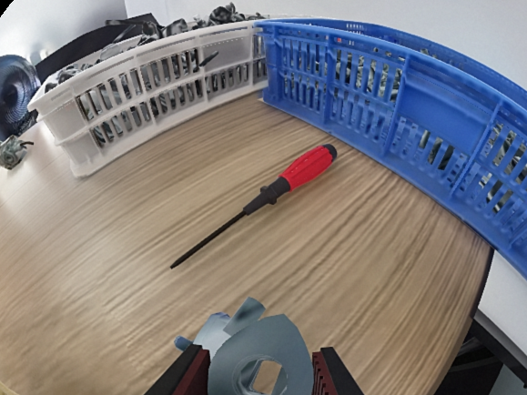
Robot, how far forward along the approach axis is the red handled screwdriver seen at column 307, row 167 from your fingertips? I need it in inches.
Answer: ~5.7 inches
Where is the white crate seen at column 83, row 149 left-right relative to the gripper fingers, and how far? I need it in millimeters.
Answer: left by 269 millimeters
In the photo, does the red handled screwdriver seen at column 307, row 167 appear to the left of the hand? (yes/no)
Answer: no
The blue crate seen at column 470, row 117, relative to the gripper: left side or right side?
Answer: right
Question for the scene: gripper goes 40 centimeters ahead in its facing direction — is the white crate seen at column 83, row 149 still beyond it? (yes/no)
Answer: no
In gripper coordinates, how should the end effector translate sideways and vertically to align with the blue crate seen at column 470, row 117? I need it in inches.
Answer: right by 7.2 inches, up by 5.9 inches
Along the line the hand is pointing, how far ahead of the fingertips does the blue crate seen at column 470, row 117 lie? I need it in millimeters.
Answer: ~69 millimeters
